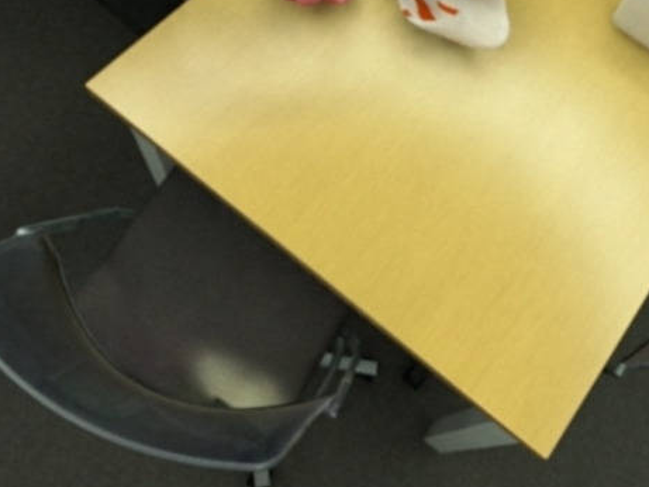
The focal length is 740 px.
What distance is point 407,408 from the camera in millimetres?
2108

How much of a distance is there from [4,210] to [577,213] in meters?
1.640

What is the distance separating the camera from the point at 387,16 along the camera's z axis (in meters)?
1.298

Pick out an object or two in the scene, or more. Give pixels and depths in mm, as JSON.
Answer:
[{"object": "chair", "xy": [211, 365], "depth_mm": 1354}, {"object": "white bag", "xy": [475, 21], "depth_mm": 1197}]

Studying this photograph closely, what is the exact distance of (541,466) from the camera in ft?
6.797

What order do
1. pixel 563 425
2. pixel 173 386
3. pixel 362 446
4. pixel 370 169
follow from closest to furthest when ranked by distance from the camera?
pixel 563 425, pixel 370 169, pixel 173 386, pixel 362 446

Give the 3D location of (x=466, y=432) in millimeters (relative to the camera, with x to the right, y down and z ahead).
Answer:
(312, 391, 1586)

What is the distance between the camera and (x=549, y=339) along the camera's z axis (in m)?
1.148

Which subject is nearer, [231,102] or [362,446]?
[231,102]

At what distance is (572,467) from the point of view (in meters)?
2.072

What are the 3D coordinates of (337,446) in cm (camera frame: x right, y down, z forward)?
(5.9, 52.9, 208.0)

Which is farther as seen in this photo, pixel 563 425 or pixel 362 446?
pixel 362 446

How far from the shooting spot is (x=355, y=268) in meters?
1.171

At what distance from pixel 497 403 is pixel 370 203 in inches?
14.33

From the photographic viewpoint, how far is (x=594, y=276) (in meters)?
1.177

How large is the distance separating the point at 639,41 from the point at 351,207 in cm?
64.6

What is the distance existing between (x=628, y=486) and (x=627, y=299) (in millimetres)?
1128

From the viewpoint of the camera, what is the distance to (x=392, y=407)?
2.109 meters
